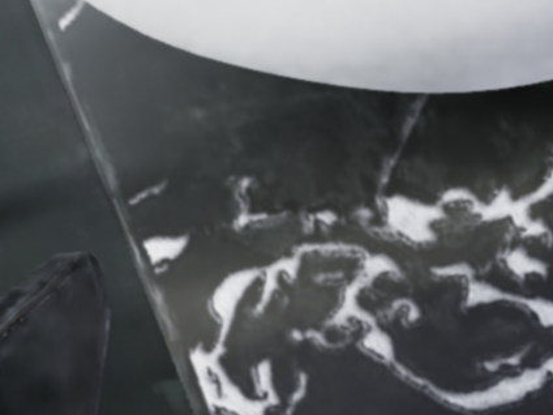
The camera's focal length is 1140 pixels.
### Give me the direct distance from the spot at pixel column 175, row 315 to the spot at pixel column 222, row 235. Report lengths in centimeters.
about 2.0 cm

### Along the viewing direction, how far away is the spot at pixel column 222, row 235 in centimeters?
about 22.5 cm

### I need the actual distance from the spot at pixel column 444, row 162 to the spot at pixel column 262, row 185, not the on-screen one. Report lengths in centimeters.
about 3.5 cm

### What distance separates the spot at pixel column 204, row 244 from the camera in centimeters?
about 22.6 cm

### Work out how far the spot at pixel column 226, row 304 is from the camera's viewpoint. Report lengths in centimeters.
about 23.0 cm

### what is distance of the spot at pixel column 444, row 162 to the camera
Report lengths in centimeters.
about 21.7 cm

### In the actual world, the spot at pixel column 264, row 98 is how far from the spot at pixel column 204, row 244 in centimeters?
about 3.2 cm

